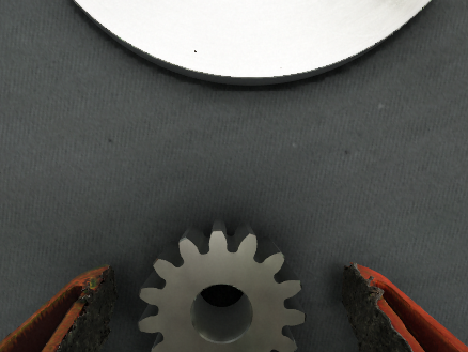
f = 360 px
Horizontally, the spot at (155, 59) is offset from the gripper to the left.
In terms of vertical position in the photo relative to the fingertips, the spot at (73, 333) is further down.
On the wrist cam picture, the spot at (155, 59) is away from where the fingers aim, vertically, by 60 millimetres up.
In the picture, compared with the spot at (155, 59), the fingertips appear lower.
